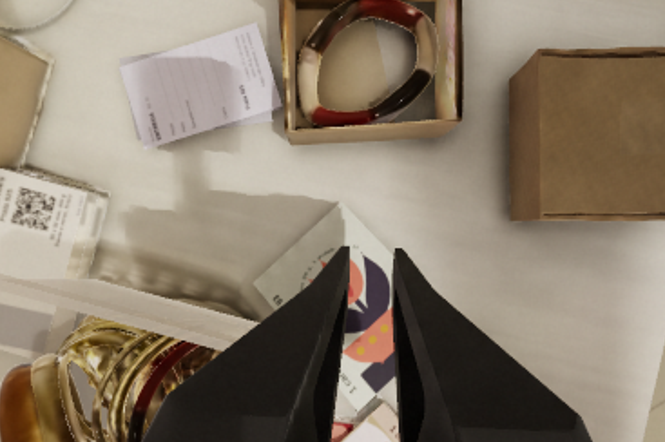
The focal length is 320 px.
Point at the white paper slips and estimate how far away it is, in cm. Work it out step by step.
Position in the image: (169, 105)
Endpoints: (132, 108), (269, 64)
Size in pixels = √((269 - 132)² + (108 - 64)²) = 144 px
True size ≈ 7.9 cm
Distance from the camera = focal length · true size / size in pixels = 320 · 7.9 / 144 = 17.6 cm
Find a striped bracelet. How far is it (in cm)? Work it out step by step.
Position in the image: (341, 118)
Endpoints: (298, 60), (438, 60)
Size in pixels = 438 - 298 = 140 px
True size ≈ 6.9 cm
Distance from the camera = focal length · true size / size in pixels = 320 · 6.9 / 140 = 15.8 cm
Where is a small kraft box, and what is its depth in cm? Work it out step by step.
Position in the image: (622, 120)
Endpoints: (610, 49), (610, 220)
Size in pixels = 220 - 49 = 171 px
True size ≈ 7.6 cm
Distance from the camera = focal length · true size / size in pixels = 320 · 7.6 / 171 = 14.2 cm
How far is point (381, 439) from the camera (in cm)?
17.0
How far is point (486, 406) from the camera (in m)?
0.047
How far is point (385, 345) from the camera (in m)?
0.173
